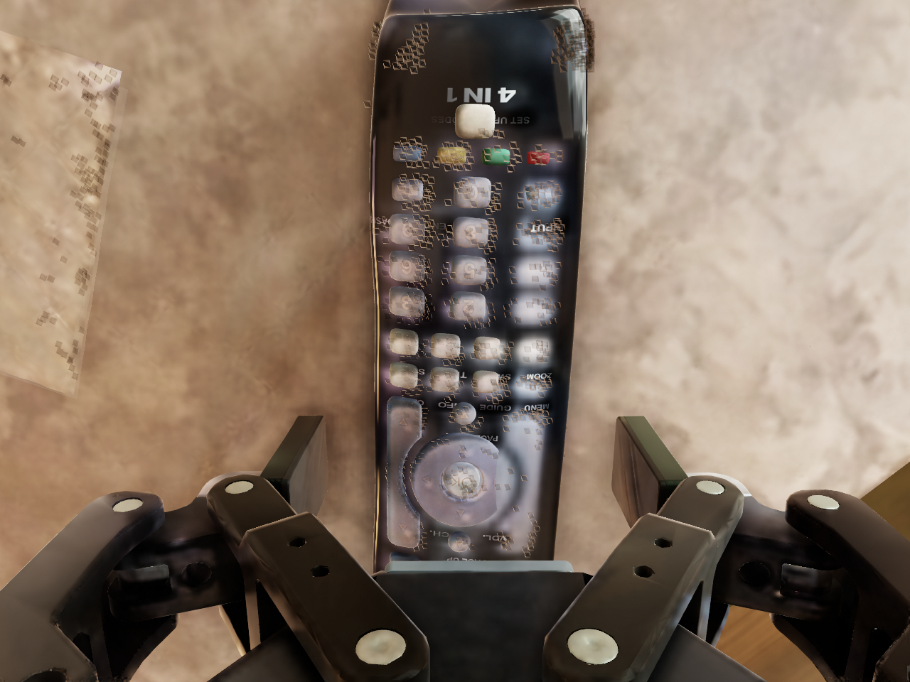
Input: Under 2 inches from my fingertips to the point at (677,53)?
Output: no
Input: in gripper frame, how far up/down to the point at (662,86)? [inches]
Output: 3.5 inches up
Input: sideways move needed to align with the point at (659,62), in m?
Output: 0.045 meters to the right
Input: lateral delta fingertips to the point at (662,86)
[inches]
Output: 1.8 inches to the right
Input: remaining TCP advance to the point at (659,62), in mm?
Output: about 6 millimeters
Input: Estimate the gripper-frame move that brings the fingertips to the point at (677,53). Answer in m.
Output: 0.049 meters to the right, then 0.097 meters up, then 0.006 meters forward
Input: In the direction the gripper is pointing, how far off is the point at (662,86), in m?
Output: about 0.006 meters
